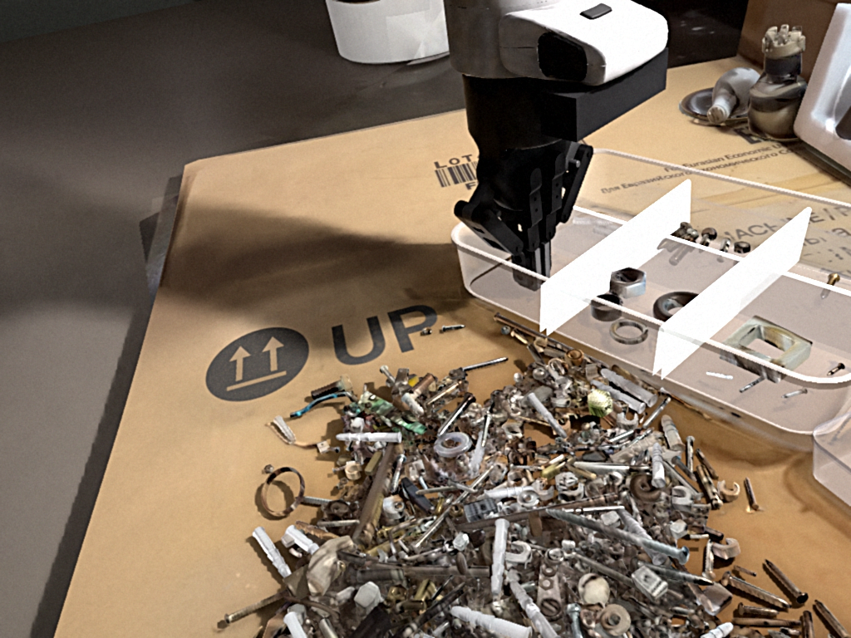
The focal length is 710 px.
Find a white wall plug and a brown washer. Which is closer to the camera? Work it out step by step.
White wall plug: pixel (510, 627), depth ≈ 32.1 cm
Brown washer: pixel (637, 493), depth ≈ 37.7 cm
Depths: 32.1 < 37.7
Closer: white wall plug
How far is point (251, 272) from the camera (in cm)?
64.2
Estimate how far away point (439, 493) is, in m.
0.401
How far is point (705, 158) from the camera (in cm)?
70.3
